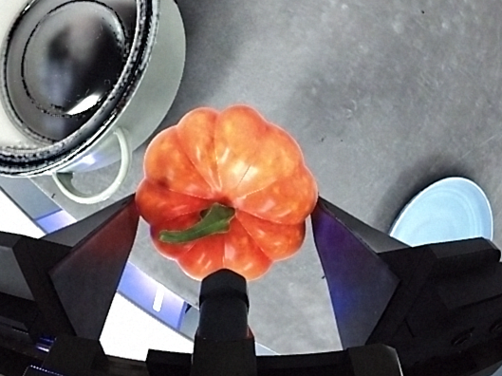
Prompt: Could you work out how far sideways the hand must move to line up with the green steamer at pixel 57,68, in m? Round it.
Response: 0.18 meters to the left

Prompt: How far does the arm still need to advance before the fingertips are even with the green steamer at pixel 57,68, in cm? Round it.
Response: Around 17 centimeters

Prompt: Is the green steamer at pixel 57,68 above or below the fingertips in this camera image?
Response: Above

